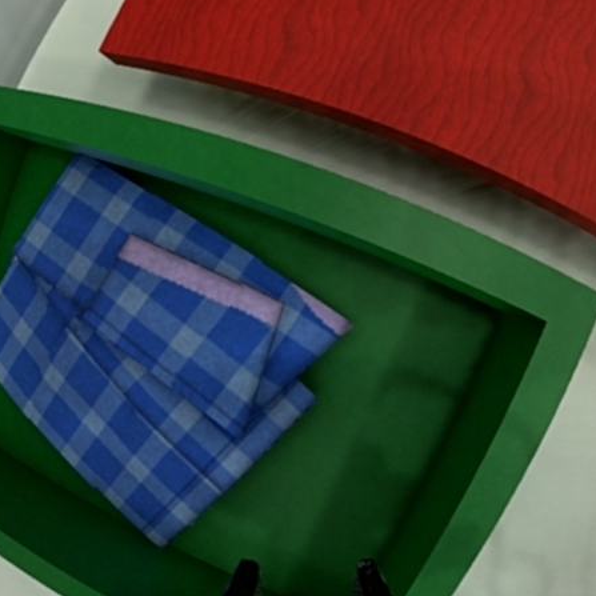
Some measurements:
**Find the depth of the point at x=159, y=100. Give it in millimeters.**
Approximately 292 millimeters

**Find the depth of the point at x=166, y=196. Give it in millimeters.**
Approximately 288 millimeters

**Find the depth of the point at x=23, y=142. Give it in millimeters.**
Approximately 297 millimeters

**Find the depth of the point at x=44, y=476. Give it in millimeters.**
Approximately 310 millimeters

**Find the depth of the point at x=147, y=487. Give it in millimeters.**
Approximately 278 millimeters

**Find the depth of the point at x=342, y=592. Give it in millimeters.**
Approximately 278 millimeters

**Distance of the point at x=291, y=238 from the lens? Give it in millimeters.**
Approximately 277 millimeters

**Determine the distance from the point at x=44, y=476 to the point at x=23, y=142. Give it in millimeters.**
Approximately 246 millimeters

